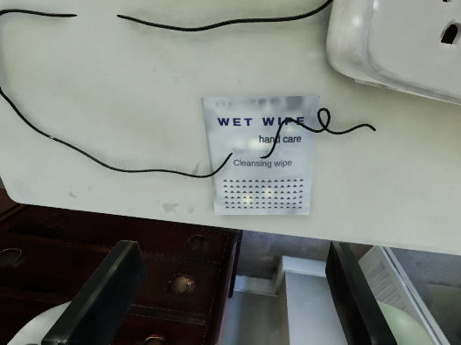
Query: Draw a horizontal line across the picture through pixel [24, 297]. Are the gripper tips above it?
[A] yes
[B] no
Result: A
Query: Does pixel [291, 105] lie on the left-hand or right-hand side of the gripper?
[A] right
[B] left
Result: A
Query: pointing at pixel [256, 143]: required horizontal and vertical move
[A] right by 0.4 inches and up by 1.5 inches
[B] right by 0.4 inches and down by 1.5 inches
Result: A
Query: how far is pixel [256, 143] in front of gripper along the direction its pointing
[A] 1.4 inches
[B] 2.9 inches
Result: A
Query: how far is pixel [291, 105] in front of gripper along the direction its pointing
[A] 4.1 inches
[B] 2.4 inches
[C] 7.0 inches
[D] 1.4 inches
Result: D
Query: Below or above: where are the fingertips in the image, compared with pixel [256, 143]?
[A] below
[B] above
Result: A
